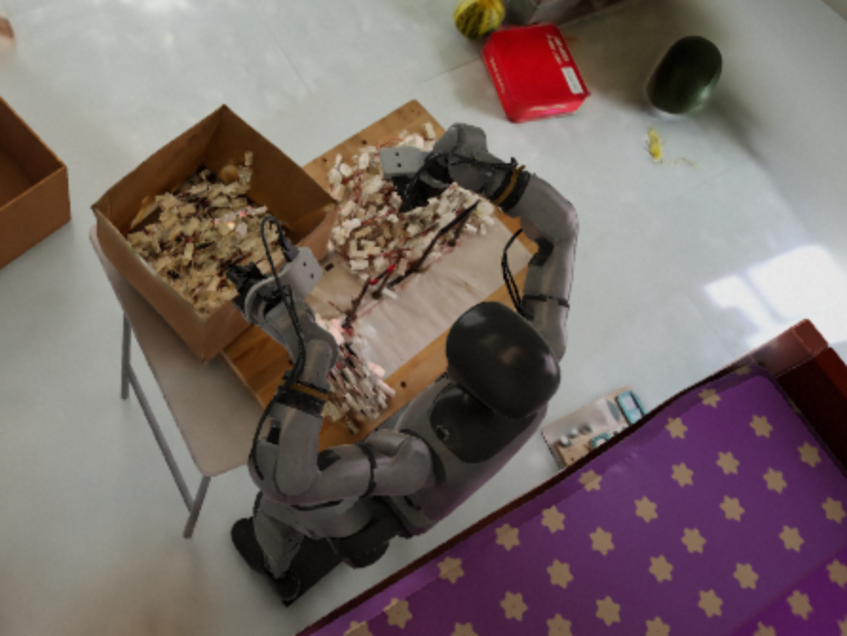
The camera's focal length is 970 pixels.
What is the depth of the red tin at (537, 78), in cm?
314.7
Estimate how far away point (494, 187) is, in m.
1.378
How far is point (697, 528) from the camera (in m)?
1.903
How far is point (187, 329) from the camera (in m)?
1.488
